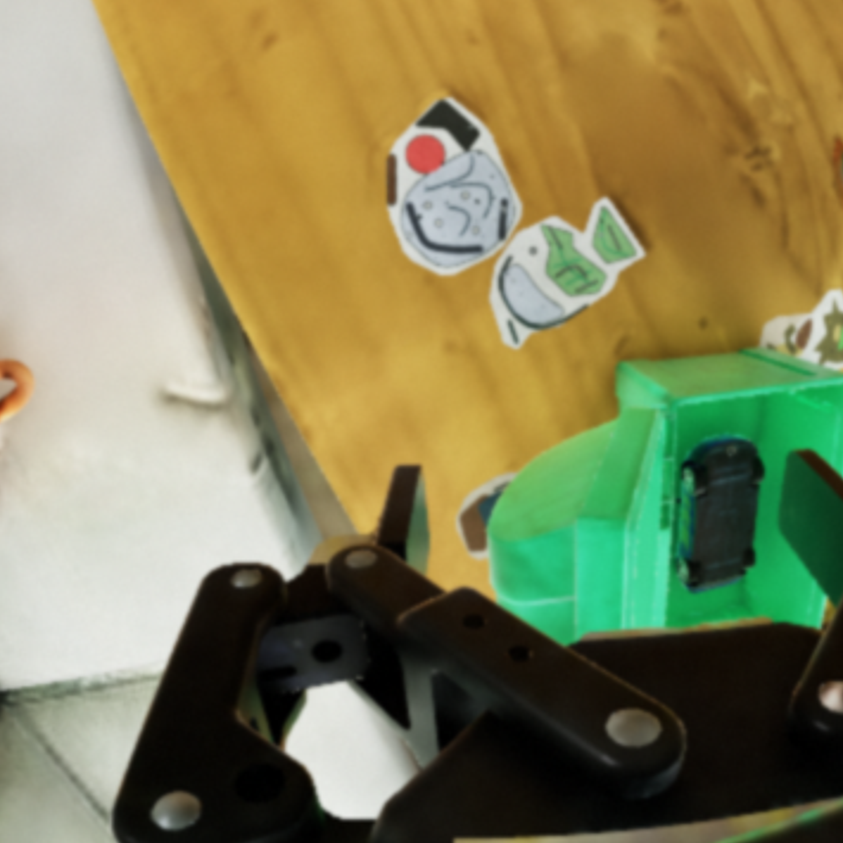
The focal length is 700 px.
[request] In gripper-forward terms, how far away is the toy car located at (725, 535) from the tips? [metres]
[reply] 0.088 metres.
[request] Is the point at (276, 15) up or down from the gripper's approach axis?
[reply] Up.
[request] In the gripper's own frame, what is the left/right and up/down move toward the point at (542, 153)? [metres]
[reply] 0.008 metres left; 0.078 metres up.
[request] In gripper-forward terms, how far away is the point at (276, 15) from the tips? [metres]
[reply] 0.091 metres.
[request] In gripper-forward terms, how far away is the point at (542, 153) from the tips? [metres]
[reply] 0.106 metres.
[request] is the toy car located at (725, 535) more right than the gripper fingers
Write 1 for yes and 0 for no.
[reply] 1
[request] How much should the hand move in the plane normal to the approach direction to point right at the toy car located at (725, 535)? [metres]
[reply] 0.070 metres right; 0.071 metres down.
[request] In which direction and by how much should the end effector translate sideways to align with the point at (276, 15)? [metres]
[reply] 0.102 metres left.
